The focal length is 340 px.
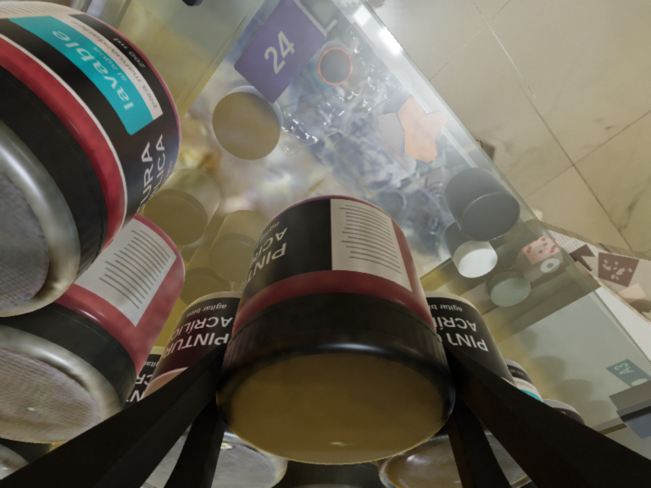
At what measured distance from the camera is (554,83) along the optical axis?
3.334 ft

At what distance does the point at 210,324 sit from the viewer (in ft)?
0.526

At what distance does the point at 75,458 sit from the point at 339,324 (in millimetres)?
54

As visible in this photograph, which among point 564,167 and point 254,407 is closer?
point 254,407

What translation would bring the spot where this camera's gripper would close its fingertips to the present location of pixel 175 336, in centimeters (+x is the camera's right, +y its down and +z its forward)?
(-7.6, 0.7, 5.1)

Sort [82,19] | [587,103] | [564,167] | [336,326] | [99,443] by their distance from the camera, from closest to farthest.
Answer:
[99,443], [336,326], [82,19], [587,103], [564,167]

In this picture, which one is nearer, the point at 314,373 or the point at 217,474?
the point at 314,373

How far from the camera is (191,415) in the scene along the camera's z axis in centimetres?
8.2

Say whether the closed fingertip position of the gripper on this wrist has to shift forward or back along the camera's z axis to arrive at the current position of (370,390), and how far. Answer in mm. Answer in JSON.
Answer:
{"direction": "back", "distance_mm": 26}

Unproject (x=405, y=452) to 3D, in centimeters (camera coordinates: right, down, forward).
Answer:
(3.1, 8.1, 13.2)

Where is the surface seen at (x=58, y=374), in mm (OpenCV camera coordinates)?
(-80, 39, 102)

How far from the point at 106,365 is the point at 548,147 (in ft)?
4.435

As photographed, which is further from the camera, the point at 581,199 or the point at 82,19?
the point at 581,199

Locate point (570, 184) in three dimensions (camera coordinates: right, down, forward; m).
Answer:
(0.865, -0.211, 1.206)

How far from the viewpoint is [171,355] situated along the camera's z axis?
0.153 metres

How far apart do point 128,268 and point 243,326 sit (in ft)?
0.219

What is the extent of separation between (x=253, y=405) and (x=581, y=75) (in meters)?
1.311

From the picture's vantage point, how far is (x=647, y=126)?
3.569ft

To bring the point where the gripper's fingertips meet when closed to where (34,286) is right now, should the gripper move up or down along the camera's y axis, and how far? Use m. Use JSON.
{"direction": "up", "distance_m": 0.027}

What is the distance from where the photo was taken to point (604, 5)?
0.905 m

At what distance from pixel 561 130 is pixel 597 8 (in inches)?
12.70

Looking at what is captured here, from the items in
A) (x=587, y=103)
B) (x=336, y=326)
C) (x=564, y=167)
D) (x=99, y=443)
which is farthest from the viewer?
(x=564, y=167)

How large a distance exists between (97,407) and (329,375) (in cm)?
8.4

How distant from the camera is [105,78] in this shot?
91 mm

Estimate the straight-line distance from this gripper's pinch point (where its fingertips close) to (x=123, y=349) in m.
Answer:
0.073

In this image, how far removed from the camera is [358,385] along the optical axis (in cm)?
8.6

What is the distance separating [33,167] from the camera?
0.066m
